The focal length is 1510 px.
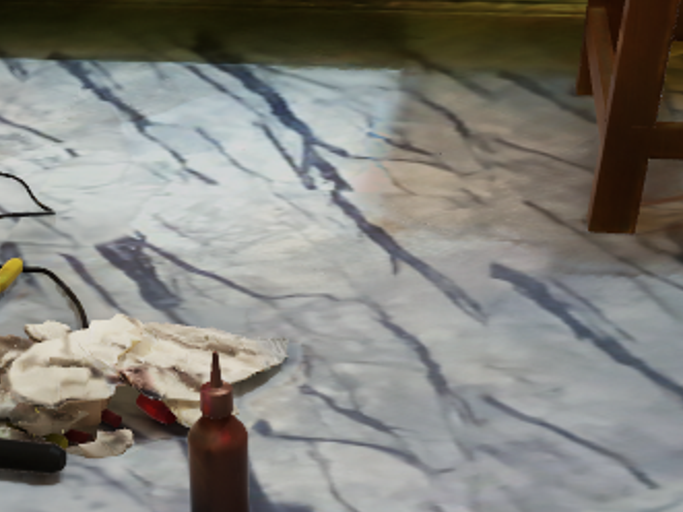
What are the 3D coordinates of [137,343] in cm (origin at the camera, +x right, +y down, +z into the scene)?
(-18.0, 7.7, 132.6)

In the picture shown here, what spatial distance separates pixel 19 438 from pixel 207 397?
22.8cm

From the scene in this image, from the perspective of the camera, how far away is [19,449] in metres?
1.207

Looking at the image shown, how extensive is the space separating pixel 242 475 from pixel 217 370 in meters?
0.087

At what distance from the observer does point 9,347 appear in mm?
1356

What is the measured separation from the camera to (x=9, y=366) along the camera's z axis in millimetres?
1315

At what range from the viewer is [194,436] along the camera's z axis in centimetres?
111.6

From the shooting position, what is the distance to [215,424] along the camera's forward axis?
1112 millimetres

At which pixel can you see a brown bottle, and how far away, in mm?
(209, 508), 1131 mm

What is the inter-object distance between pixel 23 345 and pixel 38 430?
14.0cm

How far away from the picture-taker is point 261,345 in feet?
4.588

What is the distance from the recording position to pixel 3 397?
1.276 meters

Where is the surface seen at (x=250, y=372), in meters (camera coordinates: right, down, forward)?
(-0.081, 0.104, 1.344)

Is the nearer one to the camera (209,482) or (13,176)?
(209,482)

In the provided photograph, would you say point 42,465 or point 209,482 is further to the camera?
point 42,465

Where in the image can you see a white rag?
(108, 354)

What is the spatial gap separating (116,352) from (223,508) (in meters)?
0.221

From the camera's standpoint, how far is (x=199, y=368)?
1320mm

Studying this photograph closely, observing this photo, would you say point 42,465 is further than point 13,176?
No
